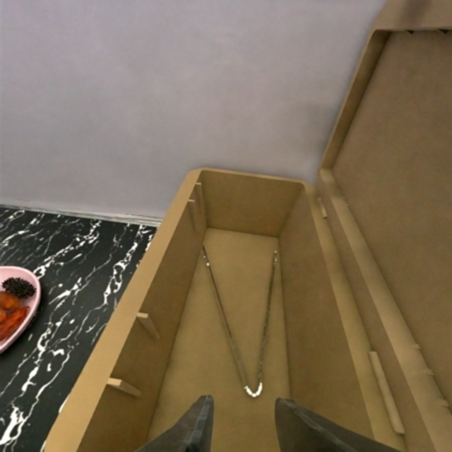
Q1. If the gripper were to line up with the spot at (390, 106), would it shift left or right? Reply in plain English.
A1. In this image, the spot at (390, 106) sits on the gripper's right.

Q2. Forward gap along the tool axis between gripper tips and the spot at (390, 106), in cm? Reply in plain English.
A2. The gripper's remaining advance to be level with the spot at (390, 106) is 19.9 centimetres.

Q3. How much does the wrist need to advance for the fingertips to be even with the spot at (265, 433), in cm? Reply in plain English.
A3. The forward offset of the spot at (265, 433) from the gripper's fingertips along the gripper's axis is 14.5 centimetres.

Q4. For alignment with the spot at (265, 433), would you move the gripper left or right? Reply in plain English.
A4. In the photo, the spot at (265, 433) is found to the right of the gripper.

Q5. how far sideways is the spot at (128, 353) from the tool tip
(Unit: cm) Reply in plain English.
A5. The lateral move that lines the hand up with the spot at (128, 353) is 10.5 centimetres to the left.

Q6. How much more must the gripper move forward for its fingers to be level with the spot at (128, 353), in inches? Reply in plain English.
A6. The forward offset of the spot at (128, 353) from the gripper's fingertips along the gripper's axis is 4.1 inches.

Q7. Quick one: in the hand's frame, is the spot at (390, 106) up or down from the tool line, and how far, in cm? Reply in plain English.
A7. The gripper's vertical error to the spot at (390, 106), expressed in its own frame, is 18.3 centimetres up.

